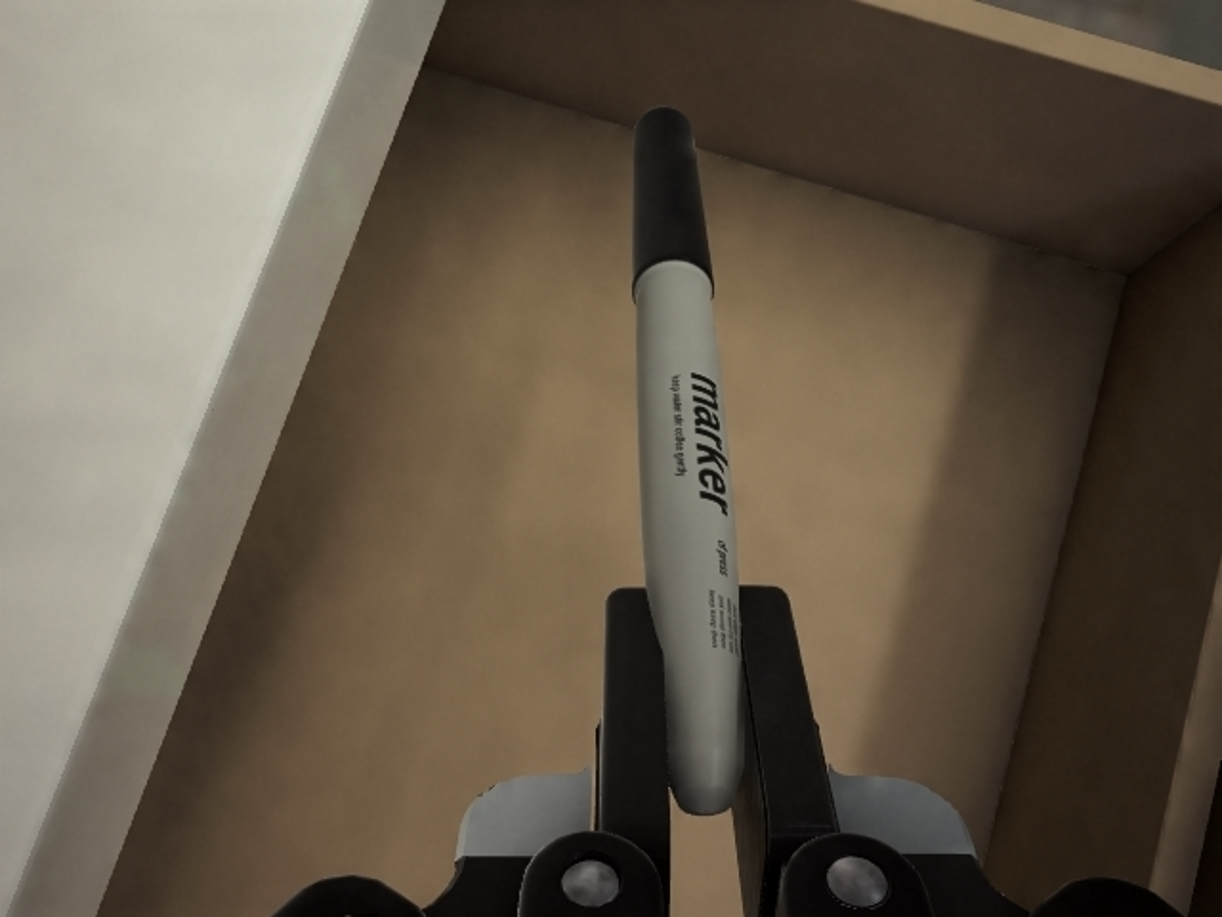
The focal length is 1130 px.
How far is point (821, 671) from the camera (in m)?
0.350
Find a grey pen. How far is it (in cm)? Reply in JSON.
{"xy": [688, 522], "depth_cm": 13.1}
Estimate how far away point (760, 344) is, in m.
0.369
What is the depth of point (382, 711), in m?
0.347
